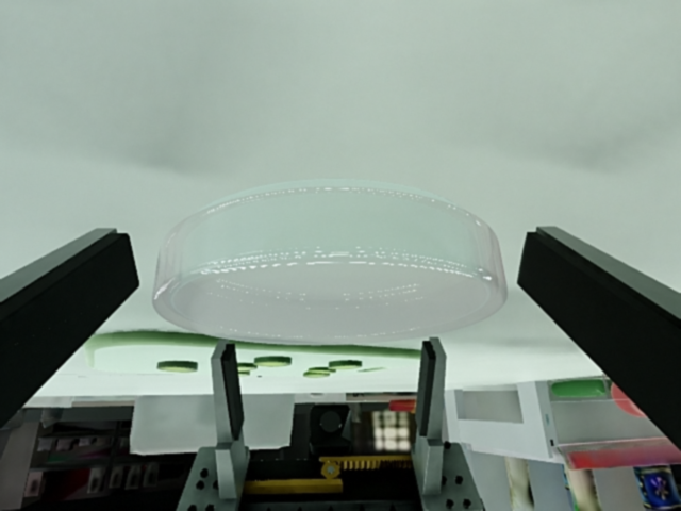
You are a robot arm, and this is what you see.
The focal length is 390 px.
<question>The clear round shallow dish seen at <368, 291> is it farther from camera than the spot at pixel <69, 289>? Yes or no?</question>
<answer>yes</answer>
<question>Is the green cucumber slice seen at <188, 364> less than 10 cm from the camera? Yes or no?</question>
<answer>no</answer>
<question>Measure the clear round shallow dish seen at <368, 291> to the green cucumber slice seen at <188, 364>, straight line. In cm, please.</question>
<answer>27.5</answer>
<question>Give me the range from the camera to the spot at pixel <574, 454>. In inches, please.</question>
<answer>30.6</answer>
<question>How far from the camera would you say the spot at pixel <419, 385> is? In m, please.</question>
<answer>0.177</answer>
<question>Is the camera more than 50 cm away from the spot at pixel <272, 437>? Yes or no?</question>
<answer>yes</answer>
